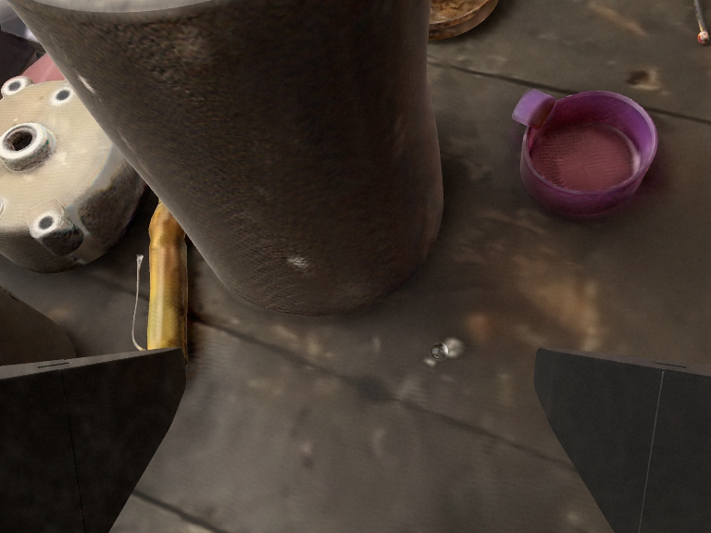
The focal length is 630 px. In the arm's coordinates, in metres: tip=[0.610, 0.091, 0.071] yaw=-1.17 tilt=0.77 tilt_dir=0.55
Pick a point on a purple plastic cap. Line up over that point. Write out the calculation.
Purple plastic cap: pixel (596, 156)
Spot straight below the gripper: (394, 437)
Error right in the picture ≈ 0.092 m
Error up in the picture ≈ 0.116 m
Picture right, in the arm's axes = (cos(yaw), sin(yaw)) = (cos(-1.17), sin(-1.17)) = (0.390, -0.921)
Picture up, in the arm's axes = (-sin(yaw), cos(yaw)) = (0.921, 0.390)
Move = error right · picture right + error up · picture up = 0.092 · (0.390, -0.921) + 0.116 · (0.921, 0.390) = (0.143, -0.039) m
Goal = tip + move = (0.610, 0.091) + (0.143, -0.039) = (0.753, 0.052) m
Distance to move = √(0.143² + (-0.039)²) = 0.148 m
Lined up before the move (within 0.02 m)? 0.148 ≥ 0.02, so no
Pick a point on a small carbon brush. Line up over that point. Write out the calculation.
Small carbon brush: pixel (697, 7)
Spot straight below the gripper: (394, 437)
Error right in the picture ≈ 0.150 m
Error up in the picture ≈ 0.196 m
Picture right, in the arm's axes = (cos(yaw), sin(yaw)) = (cos(-1.17), sin(-1.17)) = (0.390, -0.921)
Picture up, in the arm's axes = (-sin(yaw), cos(yaw)) = (0.921, 0.390)
Move = error right · picture right + error up · picture up = 0.150 · (0.390, -0.921) + 0.196 · (0.921, 0.390) = (0.239, -0.062) m
Goal = tip + move = (0.610, 0.091) + (0.239, -0.062) = (0.849, 0.029) m
Distance to move = √(0.239² + (-0.062)²) = 0.247 m
Lined up before the move (within 0.02 m)? 0.247 ≥ 0.02, so no
